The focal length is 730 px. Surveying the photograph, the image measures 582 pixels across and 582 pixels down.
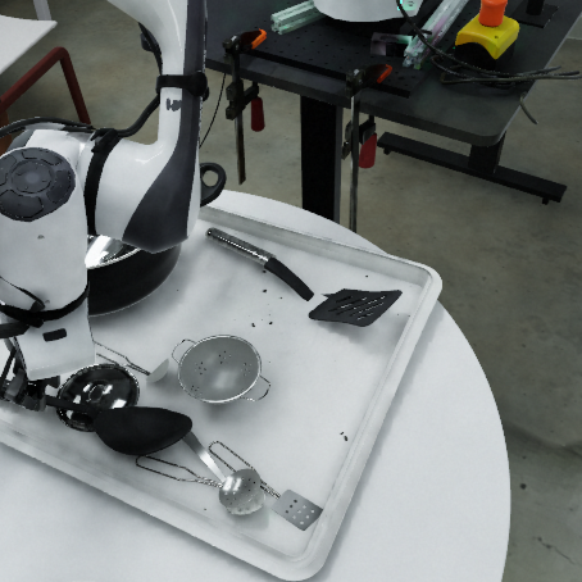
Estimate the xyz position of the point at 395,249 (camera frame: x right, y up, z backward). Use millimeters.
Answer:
(298, 119, -2084)

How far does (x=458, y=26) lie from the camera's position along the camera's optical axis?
116.4cm

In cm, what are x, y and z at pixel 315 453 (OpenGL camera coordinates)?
(2.8, -17.9, -81.1)

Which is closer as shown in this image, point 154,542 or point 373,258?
point 154,542

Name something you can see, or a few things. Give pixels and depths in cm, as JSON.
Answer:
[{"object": "black utensil", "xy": [131, 432], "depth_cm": 83.5}, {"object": "small steel strainer", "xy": [221, 378], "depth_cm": 88.3}, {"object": "wire-handled utensil", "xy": [244, 472], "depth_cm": 78.7}, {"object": "steel utensil", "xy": [209, 462], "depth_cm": 80.1}, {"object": "emergency stop button", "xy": [499, 3], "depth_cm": 103.1}]

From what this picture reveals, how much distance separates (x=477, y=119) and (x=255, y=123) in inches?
15.47

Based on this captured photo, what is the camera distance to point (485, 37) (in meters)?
1.04

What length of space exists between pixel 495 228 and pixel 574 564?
0.99m

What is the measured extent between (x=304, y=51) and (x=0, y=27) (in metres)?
1.62

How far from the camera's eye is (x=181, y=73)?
0.67 metres

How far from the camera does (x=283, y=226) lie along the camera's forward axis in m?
1.05

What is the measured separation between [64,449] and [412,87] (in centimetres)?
66.9

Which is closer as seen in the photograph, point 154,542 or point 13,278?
point 13,278

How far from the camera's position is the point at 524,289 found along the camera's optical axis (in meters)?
1.97

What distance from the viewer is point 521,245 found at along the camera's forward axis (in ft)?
6.86

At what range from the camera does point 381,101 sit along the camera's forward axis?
103.2 cm

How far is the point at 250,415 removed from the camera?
84.8 cm

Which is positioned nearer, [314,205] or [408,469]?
[408,469]
